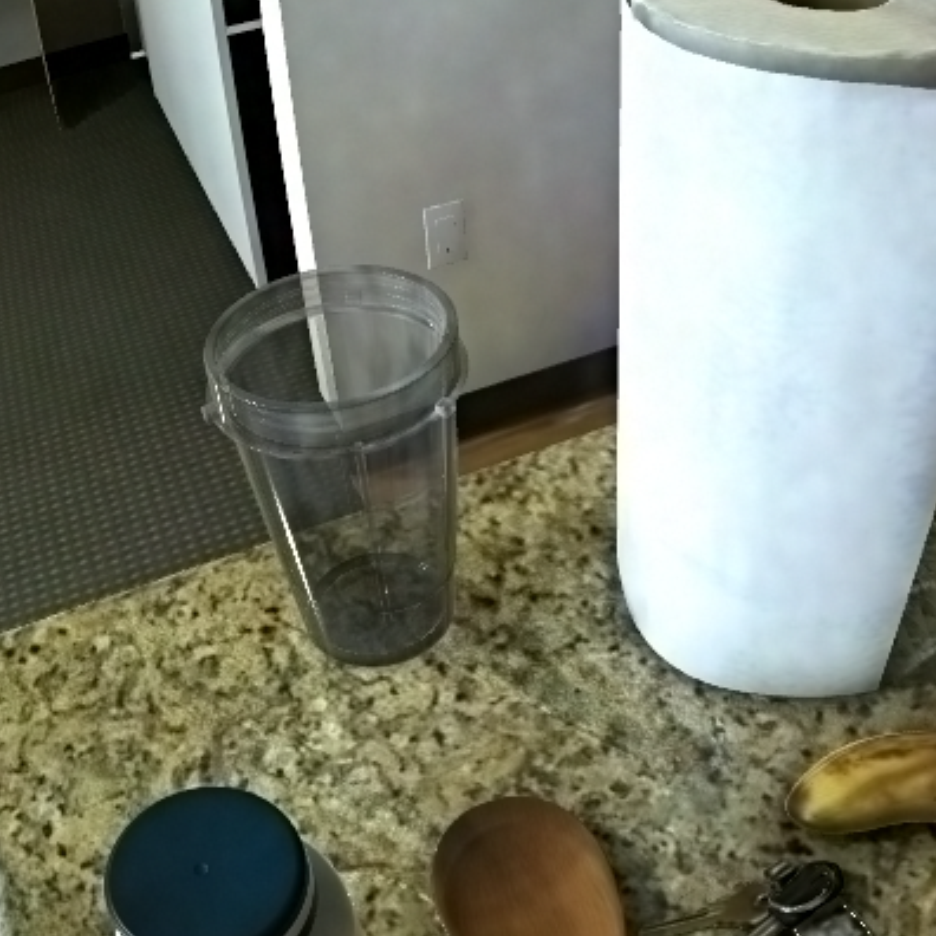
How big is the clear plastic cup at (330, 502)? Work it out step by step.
Actual size: about 17.2 cm
Edge pixels: (325, 654), (338, 265)
Size in the image = sqrt((338 - 325)^2 + (654 - 265)^2) = 389 px
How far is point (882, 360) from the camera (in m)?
0.387
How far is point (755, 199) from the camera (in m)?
0.359
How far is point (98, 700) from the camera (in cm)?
49.3
